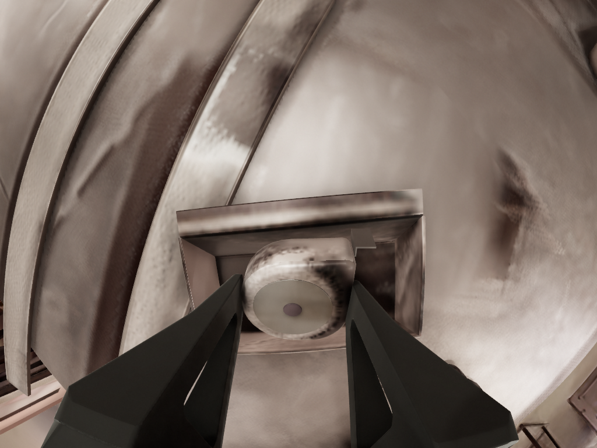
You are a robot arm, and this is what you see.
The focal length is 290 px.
Q1. how far in front of the tool tip is the long metal bar seen at 27,216, along the approach
Use a full sentence.
A1. The forward offset of the long metal bar seen at 27,216 from the gripper's fingertips along the gripper's axis is 3.6 cm.

Q2. If I wanted my jaws lined up with the long metal bar seen at 27,216, how far would I slide sideways? Use a full sentence.
A2. Laterally, the long metal bar seen at 27,216 lies away from the gripper tips by 19.2 cm left.

